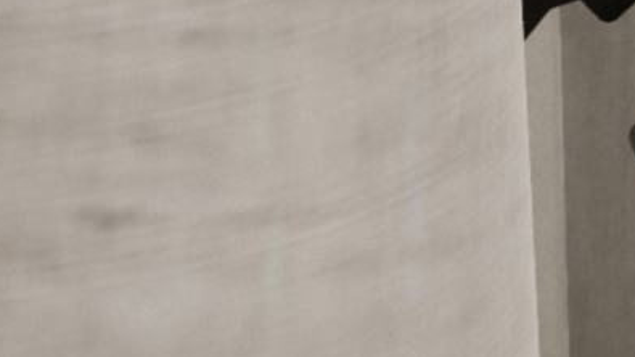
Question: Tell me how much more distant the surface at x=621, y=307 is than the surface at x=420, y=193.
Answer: 1.788m.

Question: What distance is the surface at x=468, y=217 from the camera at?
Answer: 0.226m.

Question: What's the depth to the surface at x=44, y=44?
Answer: 0.199m.

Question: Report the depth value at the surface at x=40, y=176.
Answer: 0.202m.

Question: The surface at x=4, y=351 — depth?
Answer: 0.205m.

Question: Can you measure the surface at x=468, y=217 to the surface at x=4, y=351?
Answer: 0.037m.

